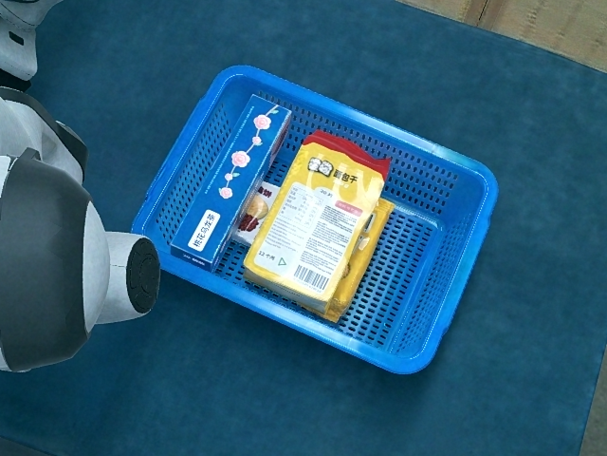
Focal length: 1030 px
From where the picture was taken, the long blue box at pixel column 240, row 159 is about 115.0 centimetres away.
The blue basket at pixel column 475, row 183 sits 116.5 centimetres from the camera.
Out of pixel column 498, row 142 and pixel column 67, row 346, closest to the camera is pixel column 67, row 346.
